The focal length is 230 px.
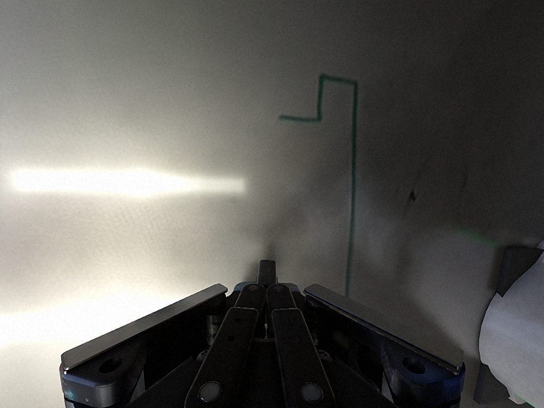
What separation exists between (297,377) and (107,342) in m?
0.06

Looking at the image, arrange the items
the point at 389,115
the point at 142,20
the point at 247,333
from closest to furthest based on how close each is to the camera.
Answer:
the point at 247,333 → the point at 142,20 → the point at 389,115

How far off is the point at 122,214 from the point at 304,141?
12.6cm

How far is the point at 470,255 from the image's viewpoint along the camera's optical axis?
0.22 metres

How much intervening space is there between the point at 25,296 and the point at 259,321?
145mm

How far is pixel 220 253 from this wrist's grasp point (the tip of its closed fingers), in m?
0.04

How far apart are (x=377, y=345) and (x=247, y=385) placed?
0.157ft

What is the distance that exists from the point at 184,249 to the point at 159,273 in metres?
0.02

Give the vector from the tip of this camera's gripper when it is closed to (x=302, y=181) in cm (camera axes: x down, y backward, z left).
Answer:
(-6.4, -0.7, -2.4)

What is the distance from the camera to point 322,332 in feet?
0.34

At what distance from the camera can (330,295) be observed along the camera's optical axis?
10.4 cm

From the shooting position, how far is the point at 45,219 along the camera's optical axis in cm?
13.2

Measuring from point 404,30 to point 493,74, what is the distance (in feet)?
0.30

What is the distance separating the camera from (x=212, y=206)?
0.15 metres

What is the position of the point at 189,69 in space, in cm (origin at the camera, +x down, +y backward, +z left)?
(-8.0, -13.8, 4.9)

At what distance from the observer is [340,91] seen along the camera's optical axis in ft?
0.53

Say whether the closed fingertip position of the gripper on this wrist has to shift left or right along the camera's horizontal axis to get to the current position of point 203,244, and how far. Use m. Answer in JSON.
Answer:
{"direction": "left", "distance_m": 0.043}

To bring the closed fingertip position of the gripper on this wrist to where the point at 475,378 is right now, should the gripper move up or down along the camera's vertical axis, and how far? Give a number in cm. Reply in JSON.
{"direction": "down", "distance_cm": 13.8}

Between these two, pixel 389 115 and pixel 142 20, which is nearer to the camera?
pixel 142 20

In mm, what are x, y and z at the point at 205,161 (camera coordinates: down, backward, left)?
(-27, -148, 42)

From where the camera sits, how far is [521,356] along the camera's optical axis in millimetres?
209

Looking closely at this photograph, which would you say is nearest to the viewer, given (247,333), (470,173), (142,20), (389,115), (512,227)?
(247,333)

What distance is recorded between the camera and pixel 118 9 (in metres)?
0.13

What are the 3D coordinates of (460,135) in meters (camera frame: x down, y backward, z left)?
(-0.057, -0.194, -0.157)

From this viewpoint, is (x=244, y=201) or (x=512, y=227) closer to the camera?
(x=244, y=201)

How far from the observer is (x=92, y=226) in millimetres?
138

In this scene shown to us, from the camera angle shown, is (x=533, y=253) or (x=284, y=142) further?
(x=533, y=253)
